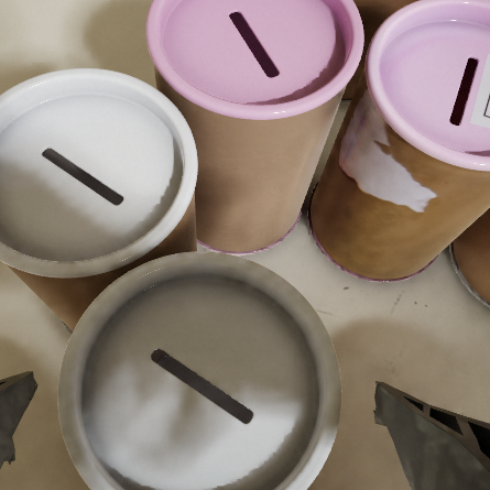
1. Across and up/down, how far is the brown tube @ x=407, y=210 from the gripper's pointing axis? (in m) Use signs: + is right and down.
(0.075, -0.040)
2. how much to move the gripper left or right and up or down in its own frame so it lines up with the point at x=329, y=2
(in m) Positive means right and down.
(0.043, -0.113)
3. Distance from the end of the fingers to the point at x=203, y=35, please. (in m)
0.125
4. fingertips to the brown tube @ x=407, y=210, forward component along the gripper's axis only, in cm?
7.4
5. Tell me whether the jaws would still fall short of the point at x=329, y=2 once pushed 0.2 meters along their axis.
no
